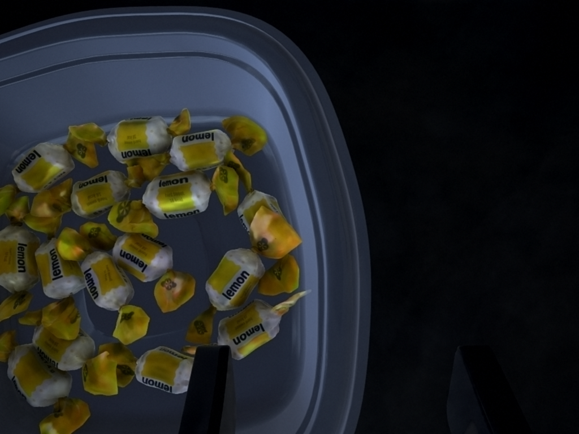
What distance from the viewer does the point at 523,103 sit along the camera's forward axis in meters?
0.216

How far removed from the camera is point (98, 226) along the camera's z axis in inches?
8.79

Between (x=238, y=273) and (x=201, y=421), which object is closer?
(x=201, y=421)

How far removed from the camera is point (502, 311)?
0.672 ft

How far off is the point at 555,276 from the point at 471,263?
31 mm

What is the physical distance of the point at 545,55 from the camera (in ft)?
0.713

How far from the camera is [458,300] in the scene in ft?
0.682

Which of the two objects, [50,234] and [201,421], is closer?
[201,421]

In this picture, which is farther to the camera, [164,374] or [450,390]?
[164,374]

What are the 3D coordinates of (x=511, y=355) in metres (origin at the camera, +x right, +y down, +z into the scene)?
(0.083, 0.052, 0.202)

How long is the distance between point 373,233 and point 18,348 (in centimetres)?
14.9

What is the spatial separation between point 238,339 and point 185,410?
0.347 ft

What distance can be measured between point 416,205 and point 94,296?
0.132 m

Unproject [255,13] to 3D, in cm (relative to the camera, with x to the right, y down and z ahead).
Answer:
(-1.5, -8.9, 23.8)

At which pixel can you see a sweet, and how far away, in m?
[120, 292], 0.212 m

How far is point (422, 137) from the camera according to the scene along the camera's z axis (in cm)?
21.9

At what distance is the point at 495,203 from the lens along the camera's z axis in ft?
0.693

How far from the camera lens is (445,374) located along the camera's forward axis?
0.670 ft
